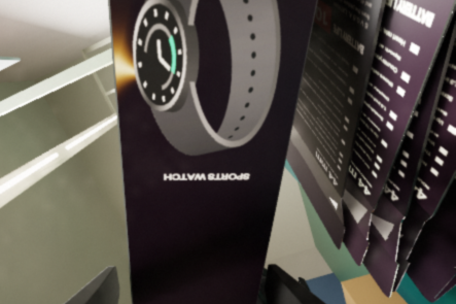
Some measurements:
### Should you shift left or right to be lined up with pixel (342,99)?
For pixel (342,99), it's right.

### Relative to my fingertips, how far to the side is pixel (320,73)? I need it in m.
Best guess: 0.047 metres right.

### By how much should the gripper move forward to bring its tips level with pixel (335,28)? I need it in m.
Around 0.008 metres to go.

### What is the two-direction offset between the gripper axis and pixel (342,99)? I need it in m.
It's 0.050 metres right and 0.067 metres up.

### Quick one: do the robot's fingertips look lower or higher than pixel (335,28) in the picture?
In the picture, the robot's fingertips appear lower than pixel (335,28).

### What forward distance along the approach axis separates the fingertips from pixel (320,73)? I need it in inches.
Approximately 0.9 inches.

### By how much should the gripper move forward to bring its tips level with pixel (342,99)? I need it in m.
About 0.010 metres.

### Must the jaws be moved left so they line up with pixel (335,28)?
no

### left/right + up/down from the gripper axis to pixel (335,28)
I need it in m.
It's 0.041 metres right and 0.088 metres up.

